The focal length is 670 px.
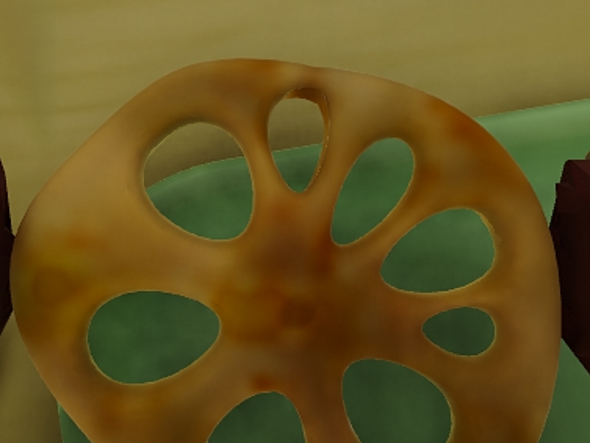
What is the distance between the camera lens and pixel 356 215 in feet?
0.380

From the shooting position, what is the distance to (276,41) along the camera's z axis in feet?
0.389

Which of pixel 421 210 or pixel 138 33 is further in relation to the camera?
pixel 138 33

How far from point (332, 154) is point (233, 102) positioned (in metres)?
0.011

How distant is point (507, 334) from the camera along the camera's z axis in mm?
69

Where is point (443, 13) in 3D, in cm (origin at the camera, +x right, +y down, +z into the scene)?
(2.6, -3.7, 12.1)

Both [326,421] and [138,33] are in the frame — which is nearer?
[326,421]

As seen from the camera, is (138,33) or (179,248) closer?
(179,248)

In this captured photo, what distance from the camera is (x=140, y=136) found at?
6.5 cm

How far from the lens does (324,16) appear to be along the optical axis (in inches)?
4.69

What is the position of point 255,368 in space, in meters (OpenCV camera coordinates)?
(-0.004, 0.014, 0.065)

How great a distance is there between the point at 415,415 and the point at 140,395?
65 mm

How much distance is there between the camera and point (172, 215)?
106 mm

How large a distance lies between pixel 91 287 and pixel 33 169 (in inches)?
2.39

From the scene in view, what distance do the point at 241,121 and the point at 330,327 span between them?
0.022 meters

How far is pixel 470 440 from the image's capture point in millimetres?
67

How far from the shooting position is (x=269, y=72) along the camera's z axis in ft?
0.215

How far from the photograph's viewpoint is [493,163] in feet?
0.219

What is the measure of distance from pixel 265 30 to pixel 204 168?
0.099ft

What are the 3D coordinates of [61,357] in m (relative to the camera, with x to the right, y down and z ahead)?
(-0.022, 0.013, 0.063)

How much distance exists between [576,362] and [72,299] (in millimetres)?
89
